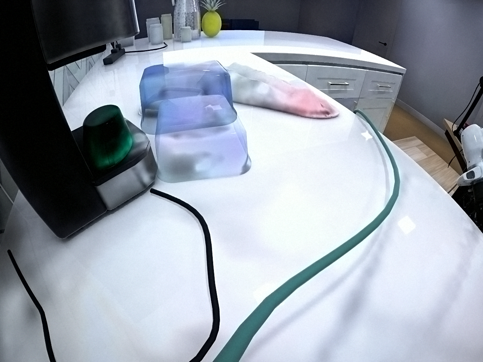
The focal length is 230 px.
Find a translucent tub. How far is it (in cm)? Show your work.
Location: (226, 152)
Endpoints: (156, 158), (247, 143)
Size in pixels = sqrt((247 - 156)**2 + (158 - 143)**2) = 92 px
Physical size ~ 10.8 cm
Distance = focal length * physical size / size in pixels = 230 * 10.8 / 92 = 27.0 cm
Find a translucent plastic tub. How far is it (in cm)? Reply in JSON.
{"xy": [207, 82], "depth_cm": 22.7}
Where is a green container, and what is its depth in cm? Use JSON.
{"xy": [113, 136], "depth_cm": 20.3}
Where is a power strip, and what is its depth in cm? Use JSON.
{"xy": [112, 57], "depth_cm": 73.9}
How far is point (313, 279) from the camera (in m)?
0.186
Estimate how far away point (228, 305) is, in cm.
16.8
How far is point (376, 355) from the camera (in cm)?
12.9
